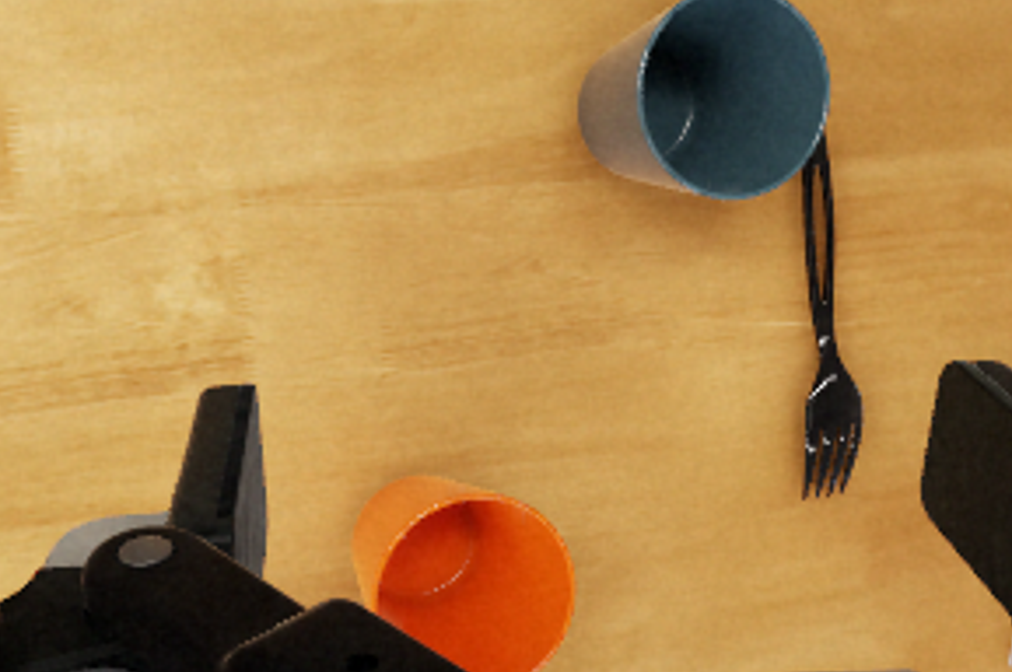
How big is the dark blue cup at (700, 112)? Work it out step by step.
Real size ≈ 9.0 cm
Endpoints: (613, 171), (817, 35)
Size in pixels = √((817 − 613)² + (171 − 35)²) = 245 px
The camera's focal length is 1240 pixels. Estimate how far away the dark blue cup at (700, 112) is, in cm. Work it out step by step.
Distance = focal length × real size ÷ size in pixels = 1240 × 9.0 ÷ 245 = 45.6 cm
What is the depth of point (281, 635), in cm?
9.4
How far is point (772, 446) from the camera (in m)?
0.56
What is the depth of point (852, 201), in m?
0.55
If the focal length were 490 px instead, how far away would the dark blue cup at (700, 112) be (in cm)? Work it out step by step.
Distance = focal length × real size ÷ size in pixels = 490 × 9.0 ÷ 245 = 18.0 cm
